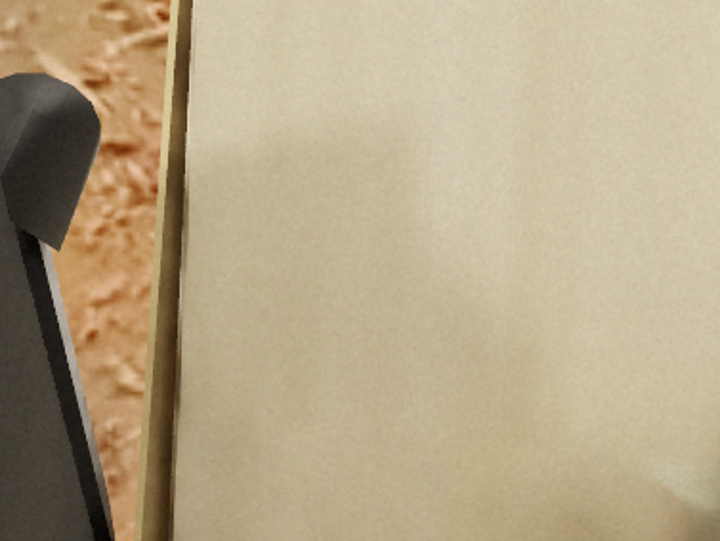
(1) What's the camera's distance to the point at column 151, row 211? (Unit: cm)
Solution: Approx. 35.1 centimeters.
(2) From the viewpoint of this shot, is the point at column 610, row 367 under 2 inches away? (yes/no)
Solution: No.
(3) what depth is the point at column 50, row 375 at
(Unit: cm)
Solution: Approx. 11.1 centimeters.
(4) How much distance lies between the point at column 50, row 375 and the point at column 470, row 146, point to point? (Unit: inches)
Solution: Approx. 1.6 inches.
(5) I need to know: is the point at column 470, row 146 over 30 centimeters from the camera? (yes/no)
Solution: No.
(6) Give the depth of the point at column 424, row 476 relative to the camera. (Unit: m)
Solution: Approx. 0.123 meters.
